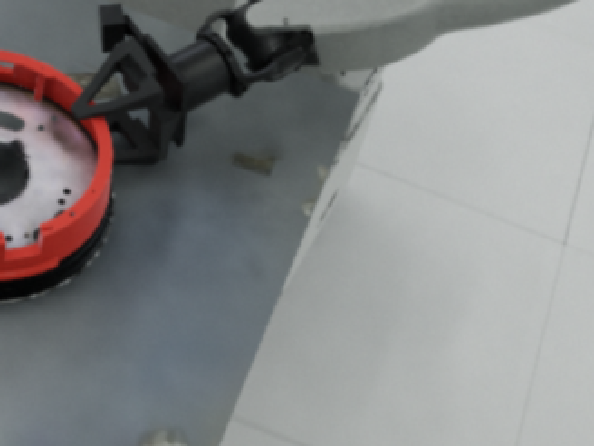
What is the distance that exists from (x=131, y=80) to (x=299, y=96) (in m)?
0.27

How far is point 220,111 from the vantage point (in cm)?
140.6

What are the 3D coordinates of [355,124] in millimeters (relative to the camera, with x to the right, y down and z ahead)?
(86, -144, 1994)

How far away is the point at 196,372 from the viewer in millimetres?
1166

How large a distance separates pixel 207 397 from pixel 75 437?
4.68 inches

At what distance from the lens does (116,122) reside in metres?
1.32

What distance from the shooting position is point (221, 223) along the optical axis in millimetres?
1295

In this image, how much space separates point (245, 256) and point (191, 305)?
0.08 metres

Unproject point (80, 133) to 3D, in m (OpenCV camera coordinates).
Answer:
(-0.199, -0.082, 1.260)

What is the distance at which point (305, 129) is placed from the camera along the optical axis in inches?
55.79

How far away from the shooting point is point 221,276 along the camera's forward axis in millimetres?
1249

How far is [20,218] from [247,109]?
318 millimetres

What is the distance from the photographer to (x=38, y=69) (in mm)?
1236

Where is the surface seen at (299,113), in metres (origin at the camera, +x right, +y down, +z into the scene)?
(0.003, -0.115, 1.433)

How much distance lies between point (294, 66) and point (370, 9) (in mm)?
99

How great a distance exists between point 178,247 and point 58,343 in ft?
0.53

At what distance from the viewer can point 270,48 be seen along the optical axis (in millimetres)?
1297

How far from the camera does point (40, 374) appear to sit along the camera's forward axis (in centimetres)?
112.8
